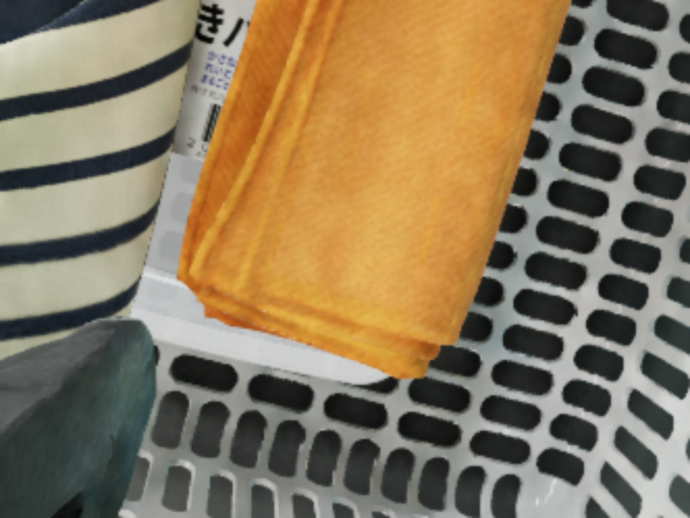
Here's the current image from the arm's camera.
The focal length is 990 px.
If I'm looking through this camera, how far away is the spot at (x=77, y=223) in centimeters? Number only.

24.2

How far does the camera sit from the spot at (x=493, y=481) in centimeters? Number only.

38.1

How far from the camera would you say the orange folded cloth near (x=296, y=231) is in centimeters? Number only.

25.7

